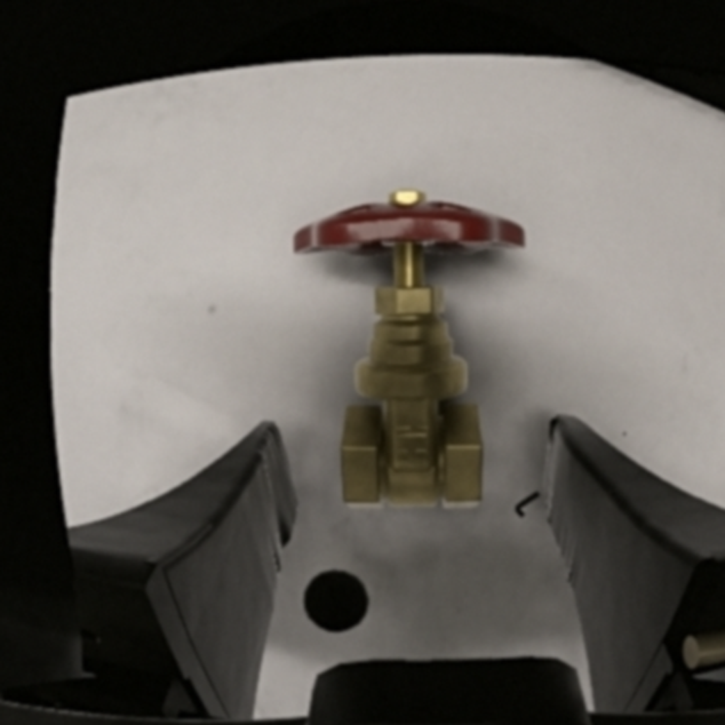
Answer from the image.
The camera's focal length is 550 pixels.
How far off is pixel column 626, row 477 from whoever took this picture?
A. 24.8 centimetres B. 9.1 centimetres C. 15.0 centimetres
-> B
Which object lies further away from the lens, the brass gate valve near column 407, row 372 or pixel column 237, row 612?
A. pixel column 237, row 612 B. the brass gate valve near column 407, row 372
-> B
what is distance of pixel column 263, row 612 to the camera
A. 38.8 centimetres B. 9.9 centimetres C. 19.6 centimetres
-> B
